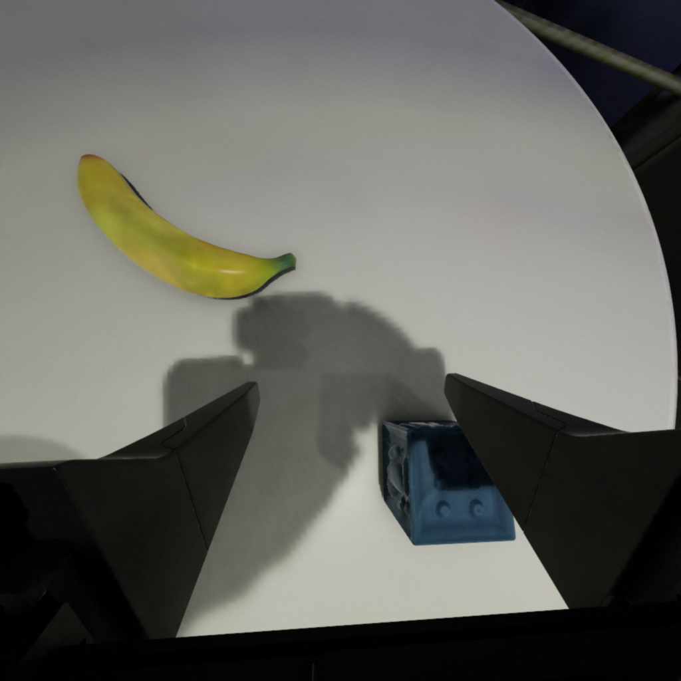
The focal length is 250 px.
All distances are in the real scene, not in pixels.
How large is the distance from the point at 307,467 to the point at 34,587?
148 mm

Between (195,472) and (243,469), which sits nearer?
(195,472)

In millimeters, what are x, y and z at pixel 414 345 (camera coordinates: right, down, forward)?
(60, 4, 201)

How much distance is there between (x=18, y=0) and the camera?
0.784 ft

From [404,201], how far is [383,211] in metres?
0.023

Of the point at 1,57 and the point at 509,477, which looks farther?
the point at 1,57

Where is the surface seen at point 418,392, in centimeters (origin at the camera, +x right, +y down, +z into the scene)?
(6.0, 4.0, 19.3)

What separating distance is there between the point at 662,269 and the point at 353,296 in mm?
309

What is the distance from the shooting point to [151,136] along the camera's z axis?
0.220 m

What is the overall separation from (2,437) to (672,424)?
19.51 inches

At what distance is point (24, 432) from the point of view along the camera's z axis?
161 millimetres

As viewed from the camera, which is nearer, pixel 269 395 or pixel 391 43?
pixel 269 395

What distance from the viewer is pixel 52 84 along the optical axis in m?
0.222

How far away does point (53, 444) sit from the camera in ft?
0.530

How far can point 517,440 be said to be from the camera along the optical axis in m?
0.075

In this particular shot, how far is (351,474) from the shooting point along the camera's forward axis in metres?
0.175

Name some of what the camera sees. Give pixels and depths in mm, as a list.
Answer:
- yellow banana [215, 278]: 165 mm

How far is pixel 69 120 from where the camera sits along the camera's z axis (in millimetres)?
216
